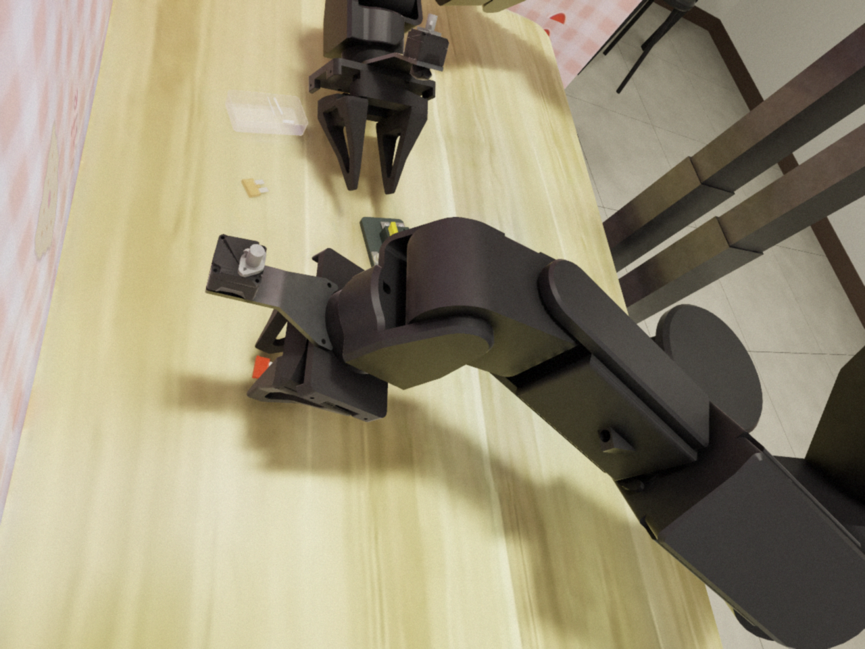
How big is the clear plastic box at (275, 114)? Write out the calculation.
Physical size ≈ 7.5 cm
Edge pixels: (227, 110), (306, 117)
Size in pixels = √((306 − 227)² + (117 − 110)²) = 79 px
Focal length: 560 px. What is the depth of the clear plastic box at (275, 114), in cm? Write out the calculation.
Depth = focal length × physical size ÷ size in pixels = 560 × 7.5 ÷ 79 = 53.2 cm
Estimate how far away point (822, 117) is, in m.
0.630
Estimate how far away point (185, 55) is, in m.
0.530
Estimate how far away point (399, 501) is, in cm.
44.4
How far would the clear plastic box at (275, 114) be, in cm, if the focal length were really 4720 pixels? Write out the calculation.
Depth = focal length × physical size ÷ size in pixels = 4720 × 7.5 ÷ 79 = 448.1 cm
